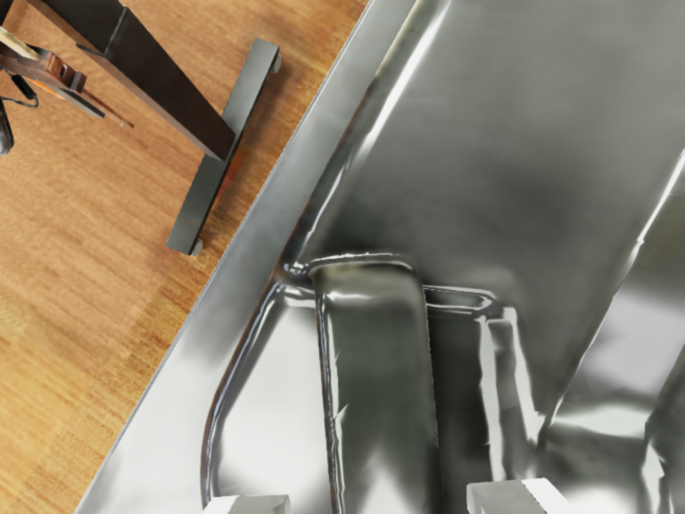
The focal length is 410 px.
(1) Farther one, point 278,3 or the clamp near 22,53? Use a full sentence.
Solution: In this photo, of point 278,3 and the clamp near 22,53, the more distant one is point 278,3.
(2) closer to camera: point 456,203 or point 76,448? Use a full sentence.
Solution: Of point 76,448 and point 456,203, the one nearer the lens is point 456,203.
(3) Could you estimate how much farther point 121,34 is from the camera than point 670,12 in mm? Use a full sentence.
Solution: Point 121,34 is more remote from the camera than point 670,12 by 487 millimetres.
